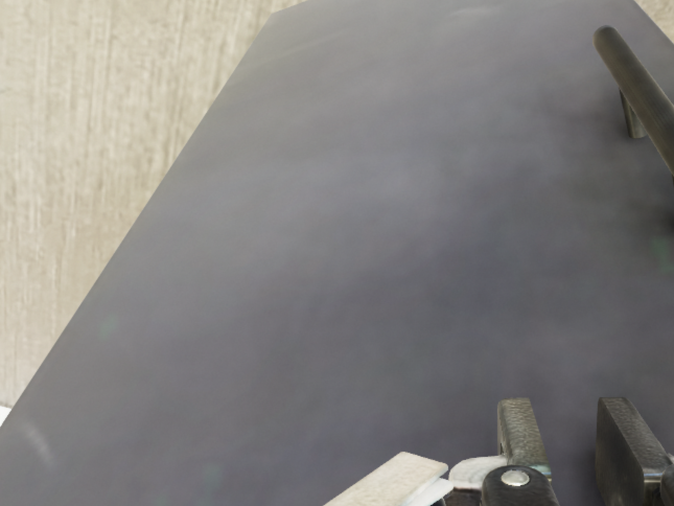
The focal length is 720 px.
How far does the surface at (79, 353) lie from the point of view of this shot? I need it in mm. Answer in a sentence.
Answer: The depth of the surface at (79, 353) is 318mm.
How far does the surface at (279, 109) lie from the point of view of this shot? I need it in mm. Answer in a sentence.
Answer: The depth of the surface at (279, 109) is 498mm.
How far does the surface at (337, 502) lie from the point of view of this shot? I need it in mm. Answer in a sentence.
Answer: The depth of the surface at (337, 502) is 107mm.
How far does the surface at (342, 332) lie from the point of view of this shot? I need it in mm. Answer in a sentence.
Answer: The depth of the surface at (342, 332) is 255mm.
